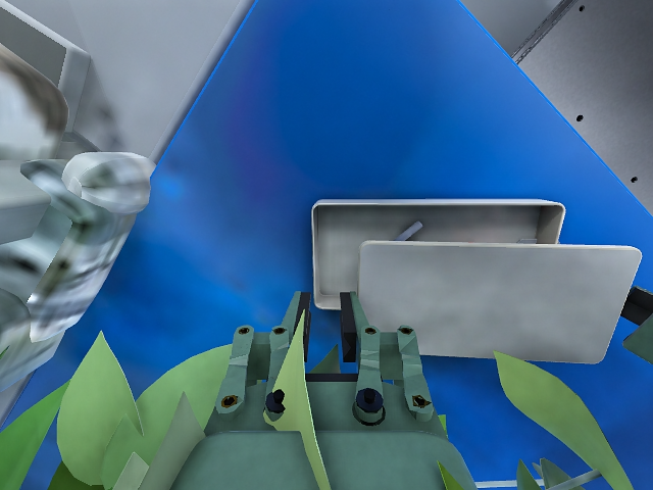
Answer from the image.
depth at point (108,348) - 5.8in.
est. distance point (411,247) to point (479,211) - 3.0in.
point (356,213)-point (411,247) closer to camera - Point (411,247).
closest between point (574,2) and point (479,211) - Point (479,211).
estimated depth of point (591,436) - 4.2in.
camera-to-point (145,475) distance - 2.8in.
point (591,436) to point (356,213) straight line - 6.8in.
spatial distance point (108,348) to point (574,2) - 33.6in.
